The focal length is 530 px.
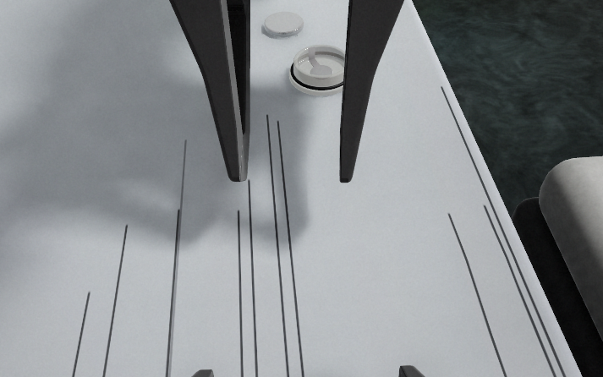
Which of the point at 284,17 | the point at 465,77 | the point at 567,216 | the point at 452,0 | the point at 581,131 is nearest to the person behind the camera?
the point at 284,17

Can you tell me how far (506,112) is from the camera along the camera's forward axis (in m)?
0.910

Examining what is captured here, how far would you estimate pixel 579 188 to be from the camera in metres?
0.555

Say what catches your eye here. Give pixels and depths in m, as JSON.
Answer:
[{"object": "plain grey disc", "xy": [291, 21], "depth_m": 0.267}]

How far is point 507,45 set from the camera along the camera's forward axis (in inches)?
41.06

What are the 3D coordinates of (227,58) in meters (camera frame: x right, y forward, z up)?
(-0.021, 0.147, 0.036)

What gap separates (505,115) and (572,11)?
0.400m

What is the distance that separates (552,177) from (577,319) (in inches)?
6.07

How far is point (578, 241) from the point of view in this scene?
1.753ft

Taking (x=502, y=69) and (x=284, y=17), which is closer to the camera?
(x=284, y=17)

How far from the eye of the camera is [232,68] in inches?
6.02

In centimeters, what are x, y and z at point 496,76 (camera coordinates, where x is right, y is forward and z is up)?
(36.1, 97.8, 20.7)

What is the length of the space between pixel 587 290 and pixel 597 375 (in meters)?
0.082

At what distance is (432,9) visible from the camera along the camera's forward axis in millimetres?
1135

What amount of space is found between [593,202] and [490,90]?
1.500 feet

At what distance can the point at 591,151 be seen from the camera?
844 mm

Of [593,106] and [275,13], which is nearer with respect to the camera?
[275,13]

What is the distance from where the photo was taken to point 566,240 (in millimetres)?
554
